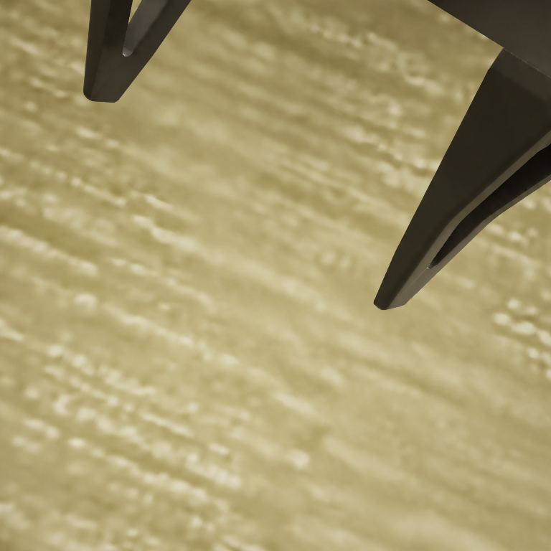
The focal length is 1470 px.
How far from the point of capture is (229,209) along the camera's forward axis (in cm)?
78.3

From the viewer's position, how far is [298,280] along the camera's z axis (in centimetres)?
77.2

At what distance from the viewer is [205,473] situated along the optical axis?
742 mm

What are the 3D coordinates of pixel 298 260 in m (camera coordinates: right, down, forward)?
(0.012, -0.008, 0.776)

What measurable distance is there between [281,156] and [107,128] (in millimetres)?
95

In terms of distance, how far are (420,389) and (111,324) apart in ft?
0.535

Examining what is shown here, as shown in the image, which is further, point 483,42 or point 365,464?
point 483,42

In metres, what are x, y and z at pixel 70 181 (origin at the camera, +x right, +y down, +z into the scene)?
(-0.109, -0.050, 0.785)

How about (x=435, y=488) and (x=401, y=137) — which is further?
(x=401, y=137)

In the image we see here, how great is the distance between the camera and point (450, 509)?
2.428 ft

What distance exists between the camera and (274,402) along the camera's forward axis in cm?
75.3

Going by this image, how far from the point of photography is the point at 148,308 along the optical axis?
76.6cm

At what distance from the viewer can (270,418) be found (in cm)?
75.1

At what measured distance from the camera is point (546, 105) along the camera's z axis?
0.320m

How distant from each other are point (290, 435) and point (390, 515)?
0.064 metres

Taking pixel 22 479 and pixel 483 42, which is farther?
pixel 483 42

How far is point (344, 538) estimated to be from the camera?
73.5 cm

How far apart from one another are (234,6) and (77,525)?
296mm

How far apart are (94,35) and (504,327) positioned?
42.0 cm

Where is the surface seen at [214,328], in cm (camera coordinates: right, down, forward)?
(-3.1, 2.8, 76.4)
